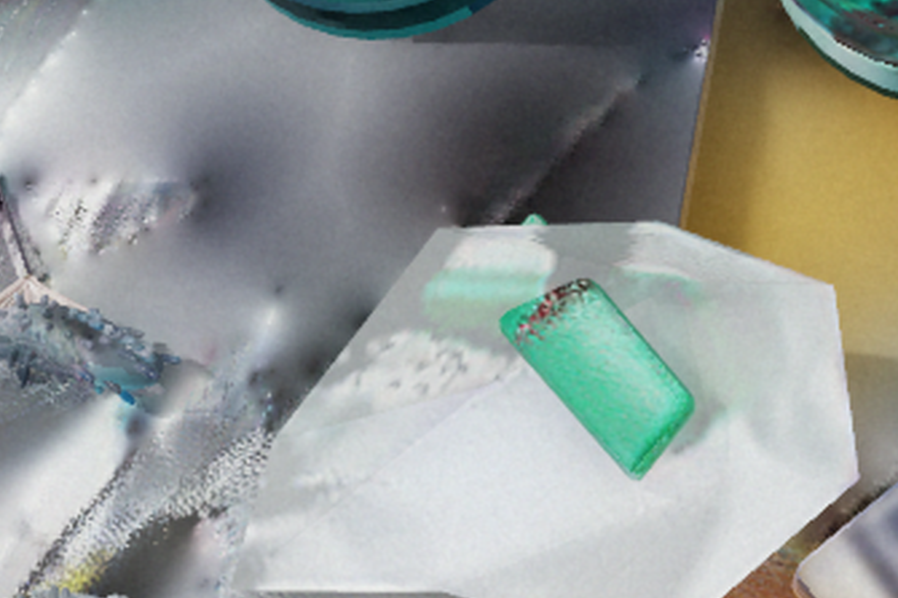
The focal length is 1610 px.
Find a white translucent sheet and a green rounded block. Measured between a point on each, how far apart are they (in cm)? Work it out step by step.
White translucent sheet: at (432, 457), depth ≈ 28.9 cm
Green rounded block: at (612, 384), depth ≈ 27.8 cm
Gap in the image plane ≈ 3.4 cm
Depth gap = 28.9 - 27.8 = 1.1 cm
Distance = √(gap in the image plane² + depth gap²) = √(3.4² + 1.1²) = 3.6 cm
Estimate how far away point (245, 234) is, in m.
0.323
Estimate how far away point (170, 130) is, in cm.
33.6
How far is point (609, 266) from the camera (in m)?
0.287
